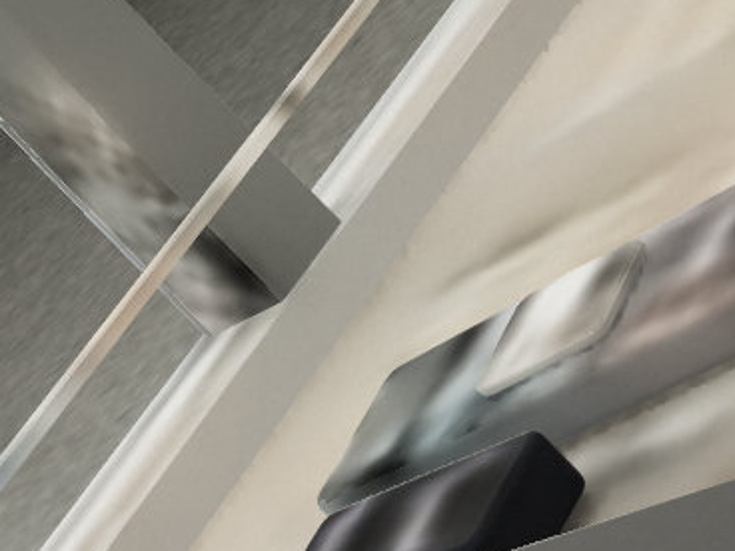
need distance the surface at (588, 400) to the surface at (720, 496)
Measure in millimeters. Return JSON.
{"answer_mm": 151}

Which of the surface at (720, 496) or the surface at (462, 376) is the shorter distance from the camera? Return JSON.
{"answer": "surface at (720, 496)"}

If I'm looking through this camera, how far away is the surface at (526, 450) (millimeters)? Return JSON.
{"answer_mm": 812}

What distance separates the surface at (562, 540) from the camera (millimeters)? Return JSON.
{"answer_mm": 737}

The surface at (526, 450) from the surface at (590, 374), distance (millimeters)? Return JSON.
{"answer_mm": 38}

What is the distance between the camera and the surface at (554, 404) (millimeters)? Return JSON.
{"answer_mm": 850}

